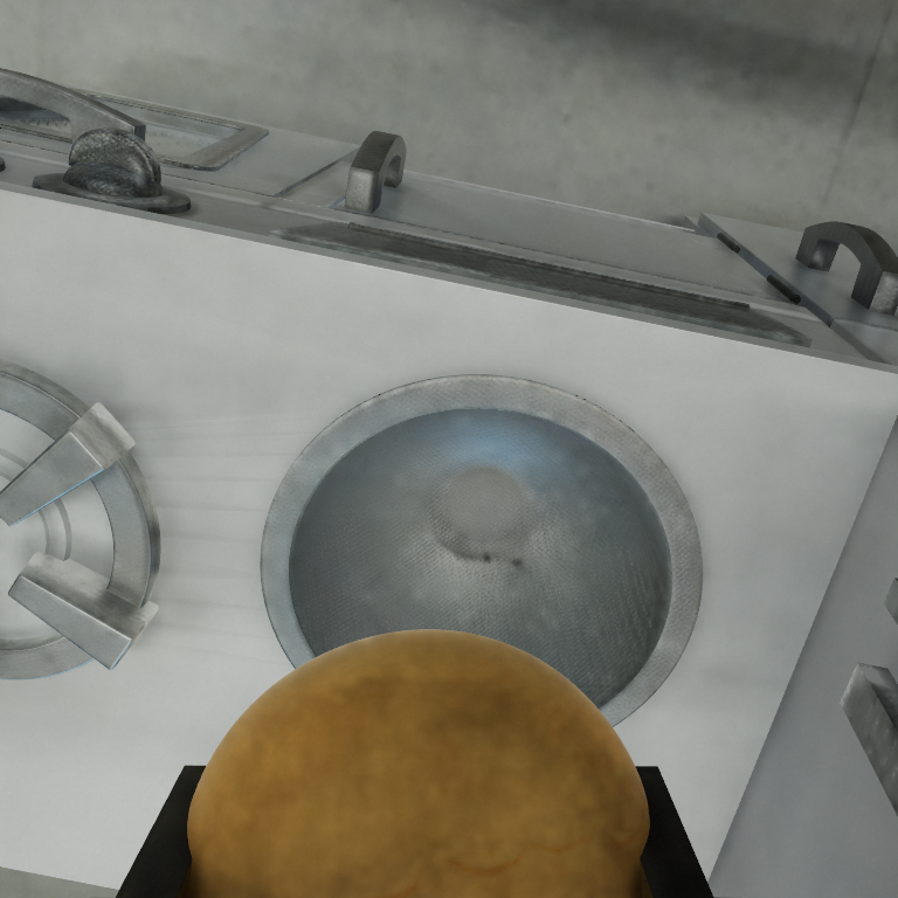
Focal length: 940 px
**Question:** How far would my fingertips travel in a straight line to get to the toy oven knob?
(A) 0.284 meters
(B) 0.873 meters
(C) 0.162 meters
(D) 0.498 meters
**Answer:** A

